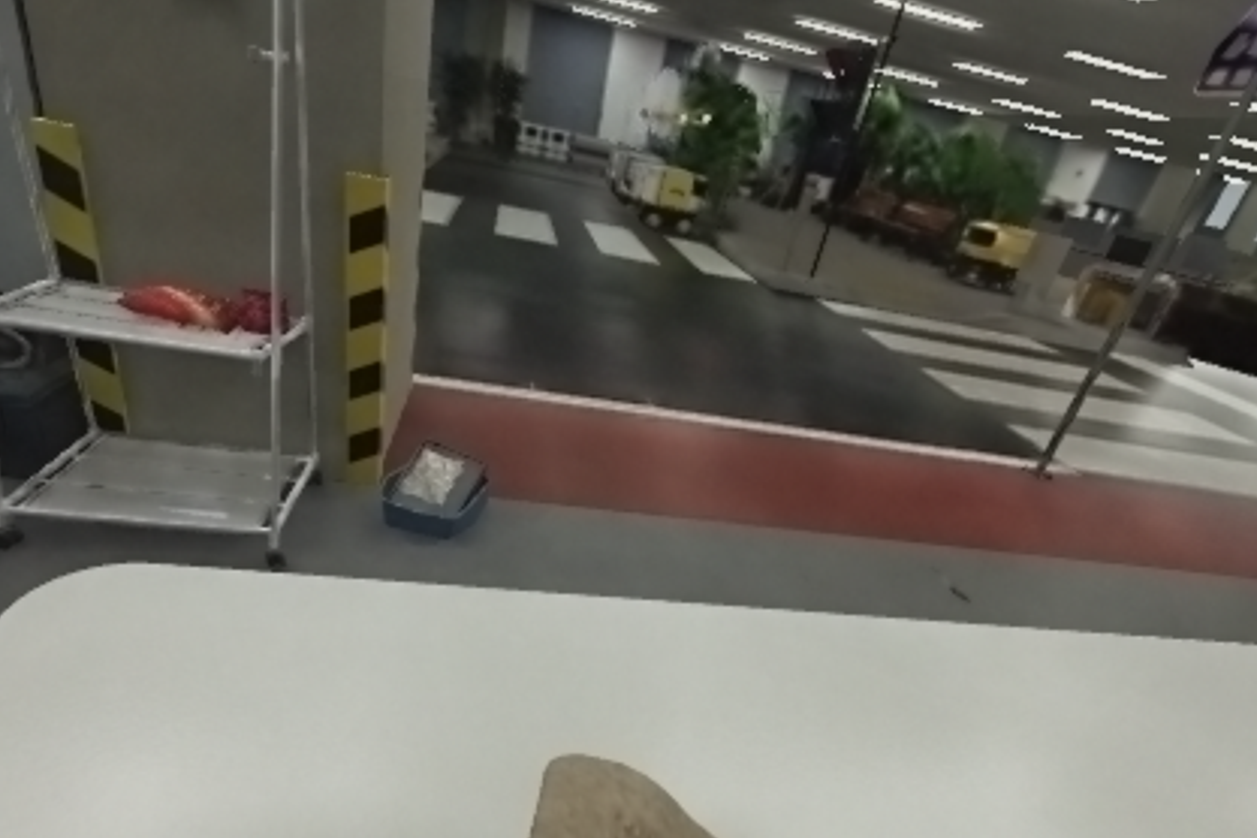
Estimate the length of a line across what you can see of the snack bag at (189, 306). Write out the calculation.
Physical span ≈ 24.4 cm
Edge pixels: (126, 293), (237, 317)
Span in pixels = √((237 − 126)² + (317 − 293)²) = 114 px
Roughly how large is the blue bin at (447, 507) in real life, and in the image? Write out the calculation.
Physical span ≈ 25.9 cm
Edge pixels: (389, 473), (481, 512)
Span in pixels = √((481 − 389)² + (512 − 473)²) = 100 px
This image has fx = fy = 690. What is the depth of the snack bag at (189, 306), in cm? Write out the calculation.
Distance = focal length × physical span ÷ span in pixels = 690 × 24.4 ÷ 114 = 147.7 cm
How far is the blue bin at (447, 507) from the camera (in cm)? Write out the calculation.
Distance = focal length × physical span ÷ span in pixels = 690 × 25.9 ÷ 100 = 178.7 cm
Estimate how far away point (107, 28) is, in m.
1.393
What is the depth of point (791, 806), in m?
0.274
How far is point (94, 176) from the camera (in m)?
1.516
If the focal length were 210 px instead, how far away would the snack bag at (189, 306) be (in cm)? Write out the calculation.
Distance = focal length × physical span ÷ span in pixels = 210 × 24.4 ÷ 114 = 44.9 cm
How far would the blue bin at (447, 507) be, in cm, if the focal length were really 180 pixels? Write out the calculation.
Distance = focal length × physical span ÷ span in pixels = 180 × 25.9 ÷ 100 = 46.6 cm
